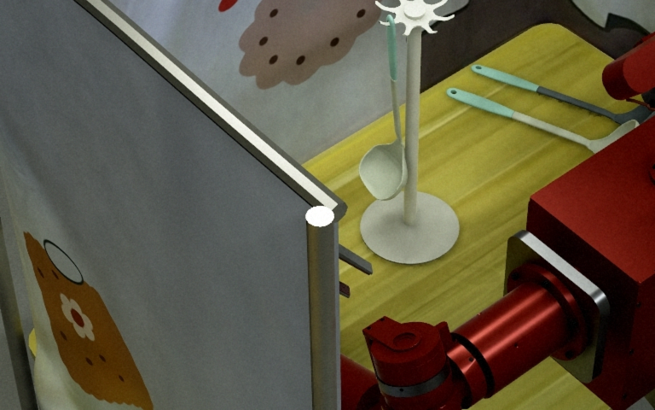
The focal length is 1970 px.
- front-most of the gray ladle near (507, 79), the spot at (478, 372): spot at (478, 372)
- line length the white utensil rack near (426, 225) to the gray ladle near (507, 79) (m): 0.3
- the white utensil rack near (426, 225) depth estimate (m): 2.8
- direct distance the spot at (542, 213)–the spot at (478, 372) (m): 0.2
